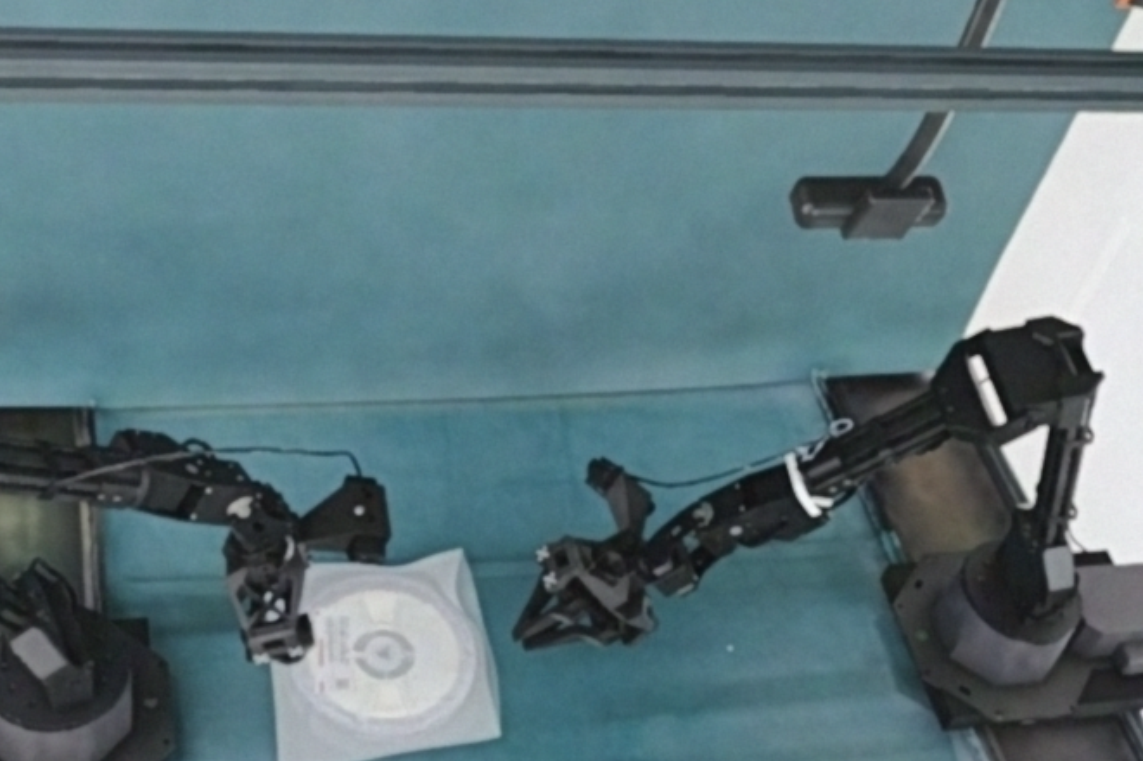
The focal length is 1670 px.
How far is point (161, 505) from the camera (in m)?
1.317
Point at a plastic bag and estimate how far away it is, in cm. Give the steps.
Location: (383, 689)
Opposite edges: (271, 671), (491, 648)
Size in the image = √((491 - 271)² + (671 - 648)²) = 221 px
Actual size ≈ 21.5 cm
Depth = focal length × actual size / size in the image = 1670 × 21.5 / 221 = 162.5 cm
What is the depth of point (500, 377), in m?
1.890
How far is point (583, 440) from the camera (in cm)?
187.5
